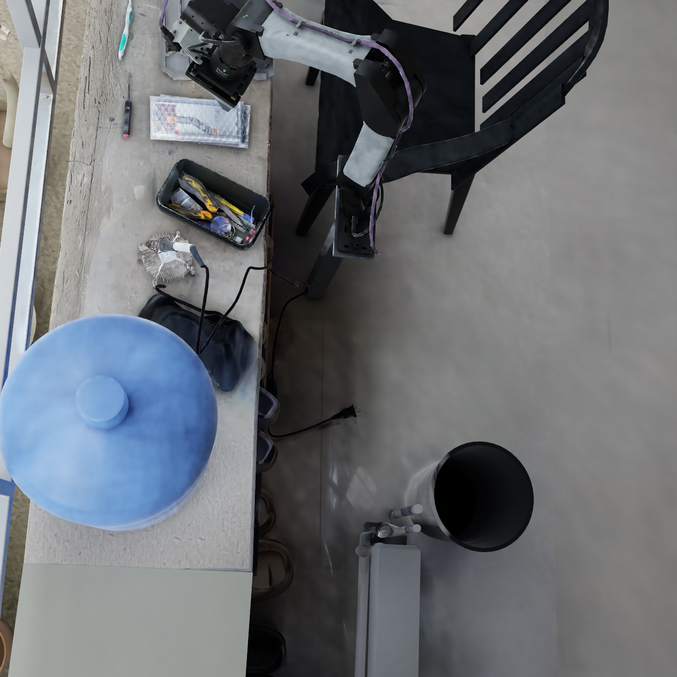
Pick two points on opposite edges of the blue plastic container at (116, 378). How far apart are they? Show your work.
Actual size ≈ 28.0 cm
Edges: (83, 524), (130, 315)
Size in the image = √((130 - 83)² + (524 - 315)²) = 214 px
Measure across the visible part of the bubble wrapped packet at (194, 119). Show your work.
Actual size ≈ 17.5 cm
Edges: (150, 117), (242, 122)
Size in the image = √((242 - 150)² + (122 - 117)²) = 92 px
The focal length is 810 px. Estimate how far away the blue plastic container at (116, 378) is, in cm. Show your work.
Depth = focal length · actual size / size in the image = 810 · 28.0 / 214 = 106.0 cm
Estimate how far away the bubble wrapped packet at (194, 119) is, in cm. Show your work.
Depth = focal length · actual size / size in the image = 810 · 17.5 / 92 = 154.1 cm
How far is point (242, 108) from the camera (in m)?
1.581
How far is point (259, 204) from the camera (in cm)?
153.6
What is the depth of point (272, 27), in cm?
120.7
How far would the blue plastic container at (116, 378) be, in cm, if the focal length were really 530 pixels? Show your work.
Depth = focal length · actual size / size in the image = 530 · 28.0 / 214 = 69.3 cm
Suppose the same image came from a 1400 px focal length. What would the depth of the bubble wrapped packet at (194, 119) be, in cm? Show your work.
Depth = focal length · actual size / size in the image = 1400 · 17.5 / 92 = 266.3 cm
